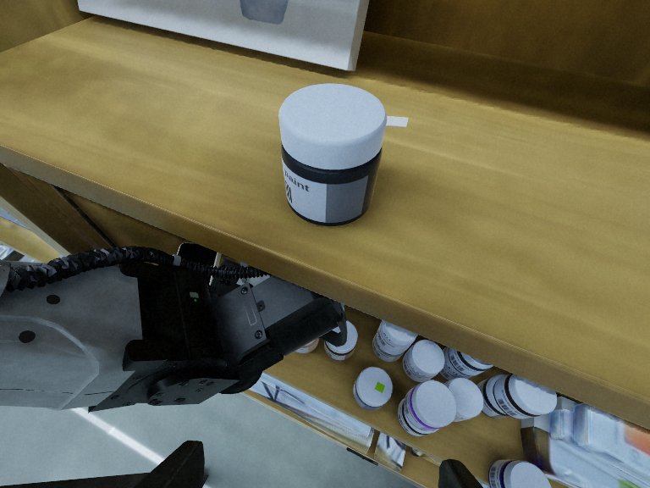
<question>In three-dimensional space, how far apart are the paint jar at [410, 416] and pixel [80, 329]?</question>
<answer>0.344 m</answer>
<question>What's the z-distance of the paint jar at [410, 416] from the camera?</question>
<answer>0.350 m</answer>
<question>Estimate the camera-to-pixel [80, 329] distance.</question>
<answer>0.133 m</answer>
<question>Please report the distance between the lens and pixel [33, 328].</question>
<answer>0.121 m</answer>
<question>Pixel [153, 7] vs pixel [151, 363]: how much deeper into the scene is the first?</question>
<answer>0.122 m</answer>
